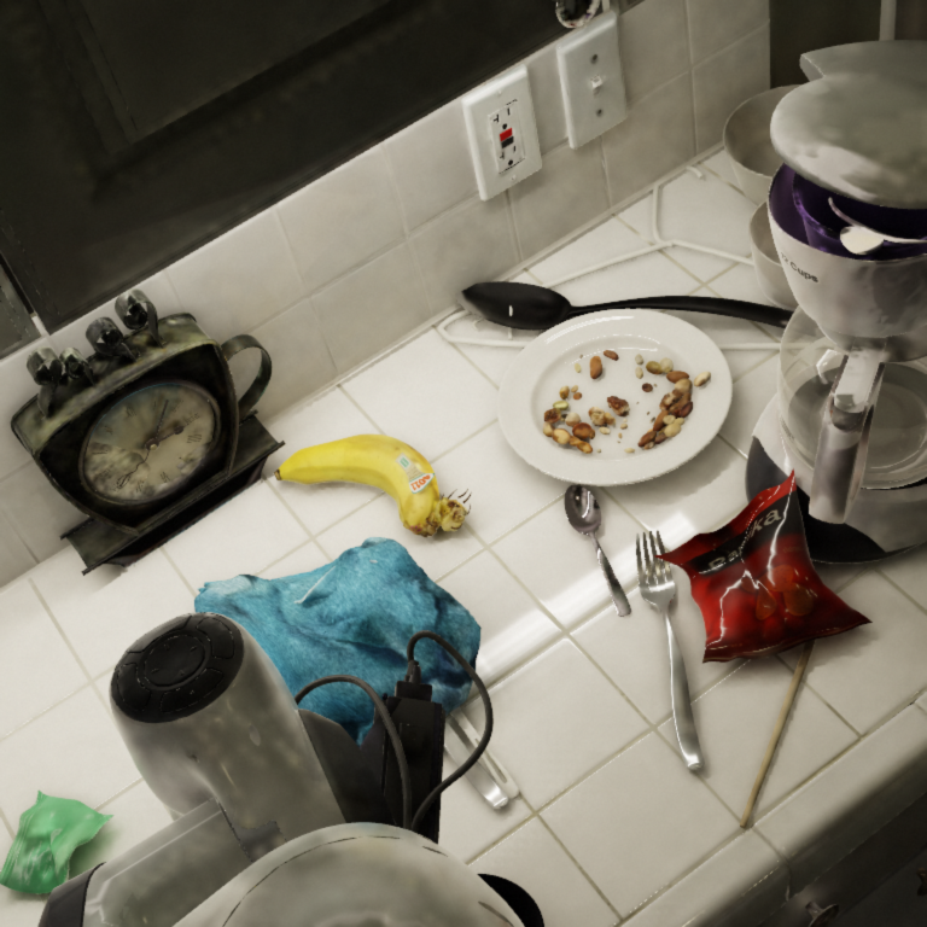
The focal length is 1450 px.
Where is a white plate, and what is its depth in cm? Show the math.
Location: (530, 369)
Edges: (497, 397), (731, 397)
Size in the image = 731 − 497 = 234 px
Real size ≈ 20.7 cm
Depth = focal length × real size / size in the image = 1450 × 20.7 / 234 = 128.3 cm
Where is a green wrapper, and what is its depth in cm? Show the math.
Location: (40, 860)
Edges: (14, 890), (77, 800)
Size in the image = √((77 − 14)² + (890 − 800)²) = 110 px
Real size ≈ 8.0 cm
Depth = focal length × real size / size in the image = 1450 × 8.0 / 110 = 105.5 cm
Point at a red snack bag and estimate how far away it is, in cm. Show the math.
Location: (754, 566)
Edges: (726, 524), (790, 648)
Size in the image = √((790 − 726)² + (648 − 524)²) = 140 px
Real size ≈ 11.3 cm
Depth = focal length × real size / size in the image = 1450 × 11.3 / 140 = 117.0 cm
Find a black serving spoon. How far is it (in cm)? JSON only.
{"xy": [528, 301], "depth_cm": 140.8}
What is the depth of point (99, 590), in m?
1.28
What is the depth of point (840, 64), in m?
1.03
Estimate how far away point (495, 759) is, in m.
1.10
